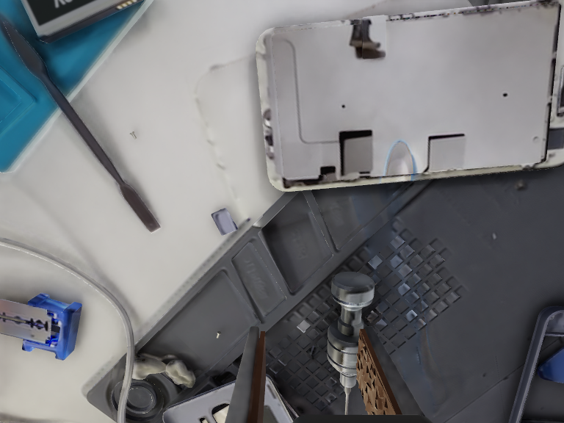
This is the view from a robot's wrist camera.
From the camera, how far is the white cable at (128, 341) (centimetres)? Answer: 18.4 centimetres
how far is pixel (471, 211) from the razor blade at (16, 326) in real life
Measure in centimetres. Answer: 26.7 centimetres
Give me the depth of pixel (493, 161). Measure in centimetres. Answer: 15.8 centimetres
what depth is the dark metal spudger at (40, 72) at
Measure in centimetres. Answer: 15.1 centimetres
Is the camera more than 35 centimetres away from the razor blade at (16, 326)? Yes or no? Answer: no
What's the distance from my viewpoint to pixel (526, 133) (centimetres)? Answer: 15.4 centimetres
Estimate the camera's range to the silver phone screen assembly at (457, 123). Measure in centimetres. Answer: 15.4 centimetres
